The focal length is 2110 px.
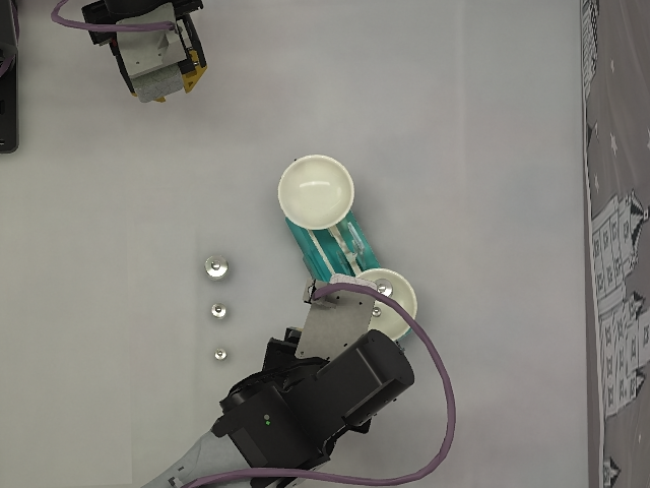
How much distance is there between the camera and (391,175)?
2060 mm

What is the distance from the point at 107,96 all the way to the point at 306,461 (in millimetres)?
571

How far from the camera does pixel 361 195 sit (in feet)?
6.749

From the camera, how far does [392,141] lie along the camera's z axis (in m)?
2.066

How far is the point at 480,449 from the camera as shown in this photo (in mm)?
2007

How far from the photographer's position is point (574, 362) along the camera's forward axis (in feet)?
6.625

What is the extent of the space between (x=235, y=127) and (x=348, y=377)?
1.516 feet

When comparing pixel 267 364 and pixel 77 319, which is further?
pixel 77 319

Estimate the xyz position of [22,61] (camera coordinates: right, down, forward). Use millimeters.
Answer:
(-301, -181, 2095)

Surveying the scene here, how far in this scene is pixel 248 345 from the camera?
2034 millimetres

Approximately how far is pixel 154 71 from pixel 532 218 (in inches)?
17.70

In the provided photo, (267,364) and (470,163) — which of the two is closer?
(267,364)

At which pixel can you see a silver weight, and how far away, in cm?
[218,272], 202.5 cm

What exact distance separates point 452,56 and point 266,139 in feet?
0.660

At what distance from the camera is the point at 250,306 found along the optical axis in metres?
2.041

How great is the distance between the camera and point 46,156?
207.7cm

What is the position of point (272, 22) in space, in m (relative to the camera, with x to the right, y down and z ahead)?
(-0.052, -0.220, 2.093)
